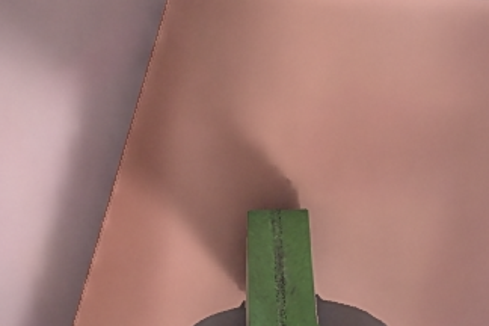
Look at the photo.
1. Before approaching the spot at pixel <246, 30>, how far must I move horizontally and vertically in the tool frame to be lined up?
0.7 cm left; 4.8 cm up
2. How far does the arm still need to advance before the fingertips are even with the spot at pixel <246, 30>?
About 0.7 cm
